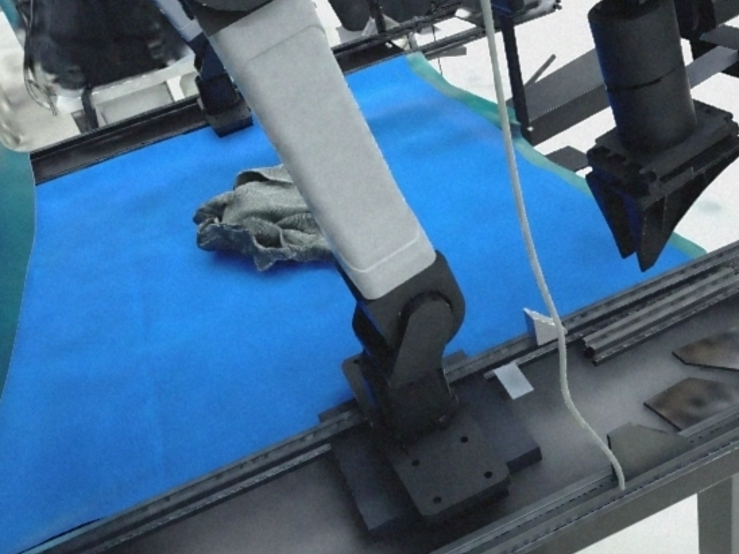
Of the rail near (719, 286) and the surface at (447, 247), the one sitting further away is the surface at (447, 247).
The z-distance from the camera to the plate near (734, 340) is 61.9 centimetres.
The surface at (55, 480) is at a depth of 70.8 centimetres.
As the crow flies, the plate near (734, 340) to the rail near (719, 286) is 5.7 centimetres.
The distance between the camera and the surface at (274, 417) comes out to 69.4 centimetres.
